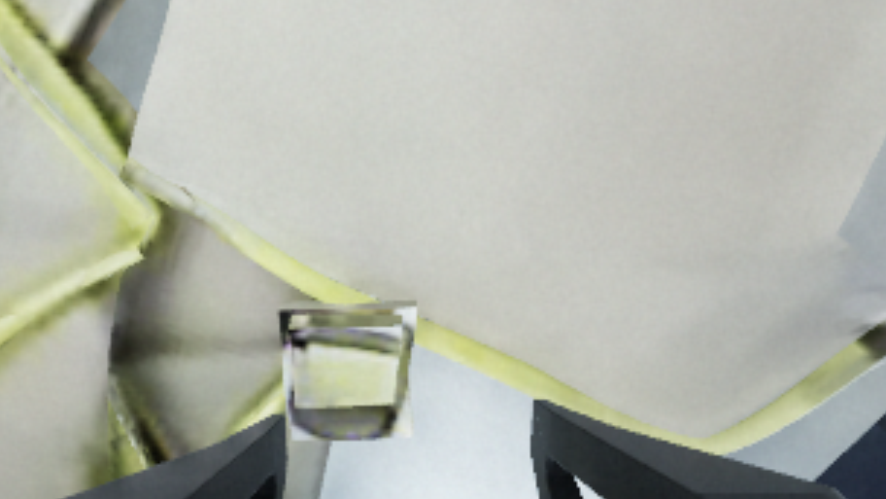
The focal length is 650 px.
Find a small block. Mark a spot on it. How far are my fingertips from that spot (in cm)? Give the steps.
Where the fingertips would meet: at (409, 433), depth ~ 15.3 cm
Small block: at (345, 360), depth ~ 20.8 cm
Forward = object depth - fingertip depth = 20.8 - 15.3 = 5.5 cm
Right of the fingertips ~ -1.9 cm
Down from the fingertips ~ -0.6 cm
Straight-line distance = sqrt(forward**2 + right**2 + down**2) = sqrt(5.5**2 + (-1.9)**2 + (-0.6)**2) = 5.8 cm
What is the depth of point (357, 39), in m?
0.173
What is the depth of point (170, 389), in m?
0.220
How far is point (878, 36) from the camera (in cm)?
13.5
